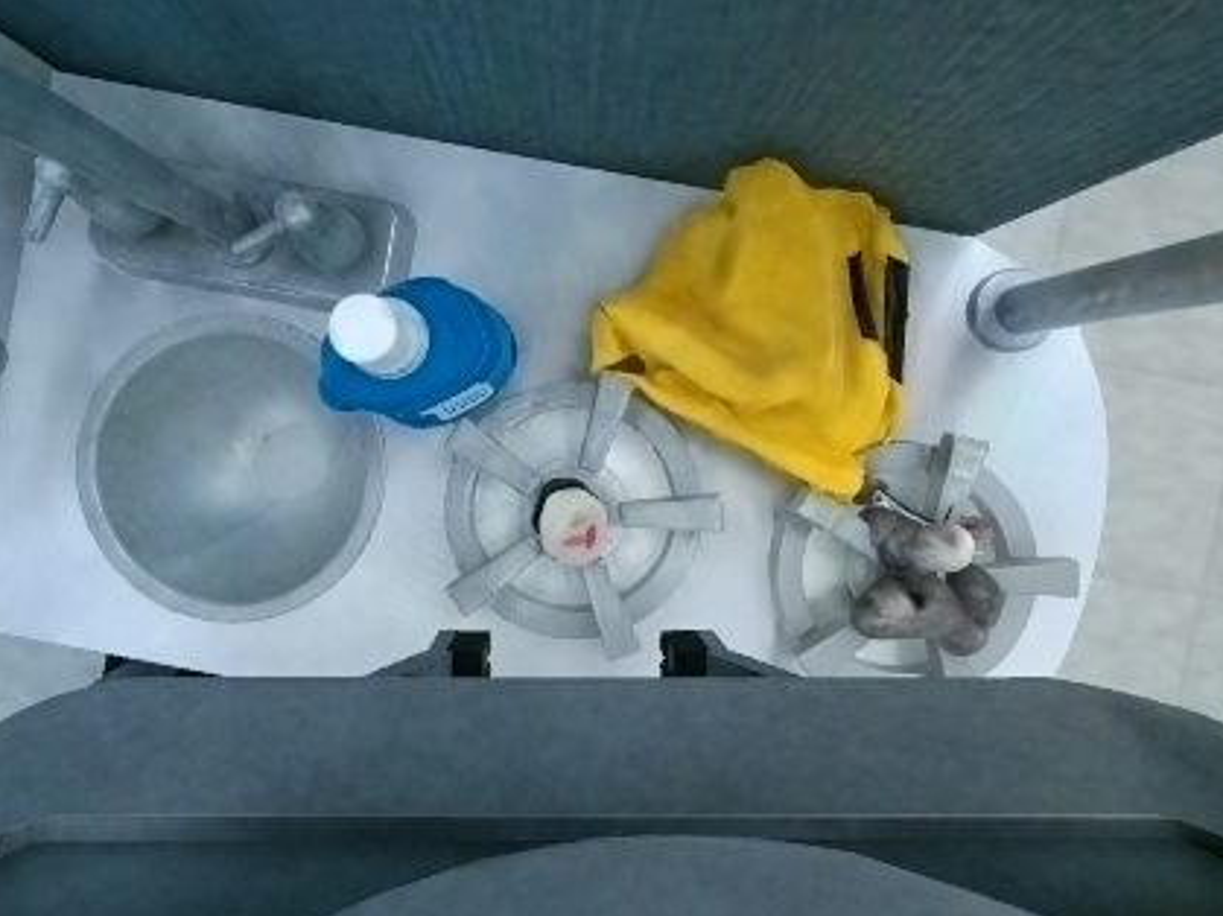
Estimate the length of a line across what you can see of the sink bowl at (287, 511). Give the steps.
Real size: about 16.0 cm
Edges: (133, 347), (323, 594)
Size in pixels = sqrt((323 - 133)^2 + (594 - 347)^2) = 312 px
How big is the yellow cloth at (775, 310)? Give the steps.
Real size: about 12.4 cm
Edges: (710, 434), (841, 189)
Size in pixels = sqrt((841 - 710)^2 + (434 - 189)^2) = 278 px
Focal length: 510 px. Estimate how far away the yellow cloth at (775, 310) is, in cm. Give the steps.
Distance from the camera = focal length * real size / size in pixels = 510 * 12.4 / 278 = 22.7 cm
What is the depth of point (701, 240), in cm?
23.7
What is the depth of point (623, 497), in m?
0.25
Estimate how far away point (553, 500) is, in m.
0.23
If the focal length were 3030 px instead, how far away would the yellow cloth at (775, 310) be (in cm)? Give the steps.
Distance from the camera = focal length * real size / size in pixels = 3030 * 12.4 / 278 = 135.2 cm
